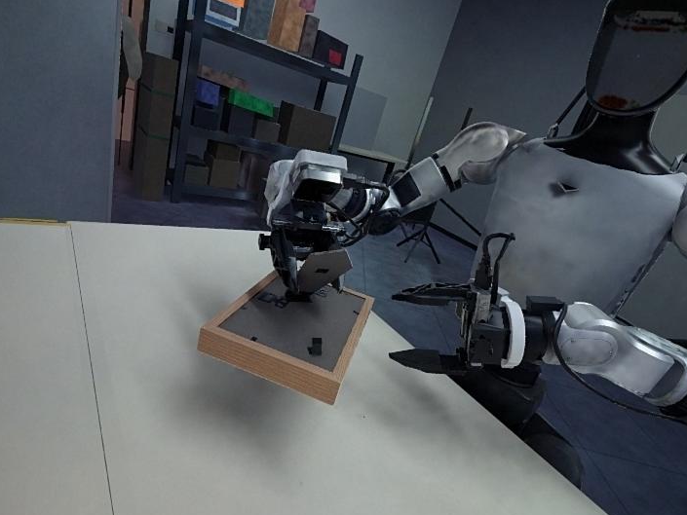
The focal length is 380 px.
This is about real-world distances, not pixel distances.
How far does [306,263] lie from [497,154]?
14.64 inches

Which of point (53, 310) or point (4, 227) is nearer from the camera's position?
point (53, 310)

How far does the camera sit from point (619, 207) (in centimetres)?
43.6

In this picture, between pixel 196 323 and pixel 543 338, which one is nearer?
pixel 543 338

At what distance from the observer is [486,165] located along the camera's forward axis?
56.1 centimetres

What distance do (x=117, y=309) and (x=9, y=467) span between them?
213mm

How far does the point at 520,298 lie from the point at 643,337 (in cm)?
18.6

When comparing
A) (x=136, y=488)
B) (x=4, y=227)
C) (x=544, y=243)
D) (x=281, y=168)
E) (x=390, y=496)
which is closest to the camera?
(x=136, y=488)

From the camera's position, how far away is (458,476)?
367mm

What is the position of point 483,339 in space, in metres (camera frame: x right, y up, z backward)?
(0.128, -0.075, -0.350)

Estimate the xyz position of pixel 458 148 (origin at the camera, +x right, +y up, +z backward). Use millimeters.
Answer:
(170, 162, -574)

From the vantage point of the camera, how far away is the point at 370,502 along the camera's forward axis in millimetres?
314

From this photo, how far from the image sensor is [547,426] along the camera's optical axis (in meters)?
0.593

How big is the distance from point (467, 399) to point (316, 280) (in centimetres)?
27.2

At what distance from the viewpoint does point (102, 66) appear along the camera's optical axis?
92.4 cm

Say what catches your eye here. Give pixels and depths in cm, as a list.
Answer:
- picture frame backing board (321, 311): 38.6 cm

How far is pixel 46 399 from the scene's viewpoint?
1.028 ft

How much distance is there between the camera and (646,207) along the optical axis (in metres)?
0.424
